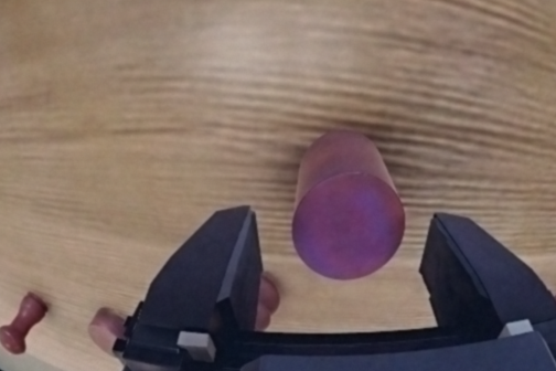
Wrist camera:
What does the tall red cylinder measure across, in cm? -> 3.2 centimetres
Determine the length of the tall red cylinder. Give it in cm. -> 5.4 centimetres
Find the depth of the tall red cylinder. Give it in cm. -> 9.8 centimetres
